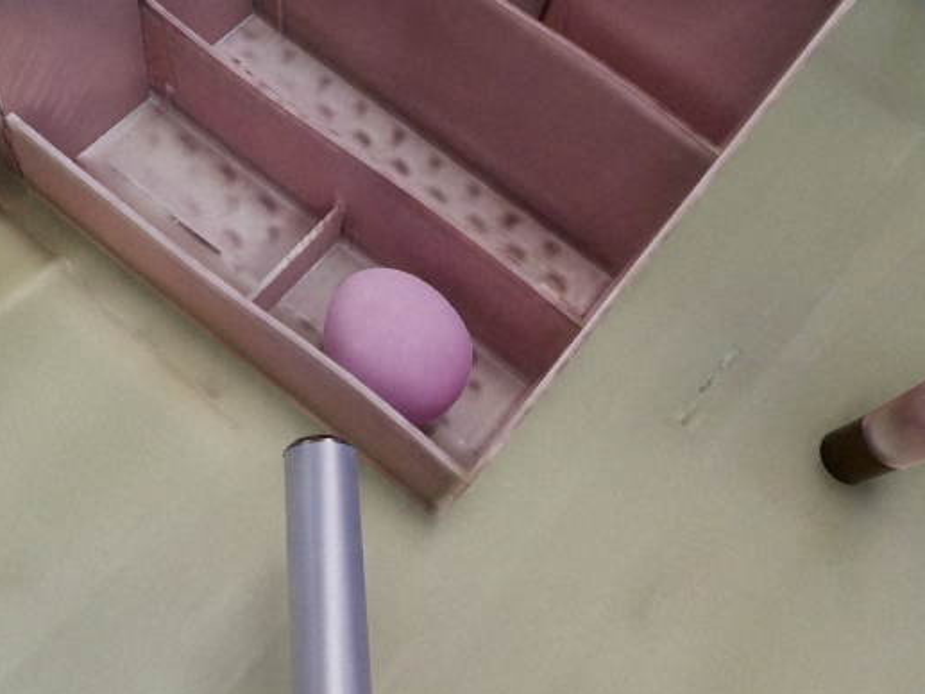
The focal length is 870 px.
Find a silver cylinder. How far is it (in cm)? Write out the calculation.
Location: (333, 516)
Opposite edges: (288, 605), (366, 602)
Size in the image = √((366 - 288)² + (605 - 602)²) = 78 px
True size ≈ 1.3 cm
Depth = focal length · true size / size in the image = 870 · 1.3 / 78 = 14.5 cm
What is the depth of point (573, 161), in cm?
26.3
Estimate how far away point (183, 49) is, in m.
0.253
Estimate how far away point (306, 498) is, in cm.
15.0
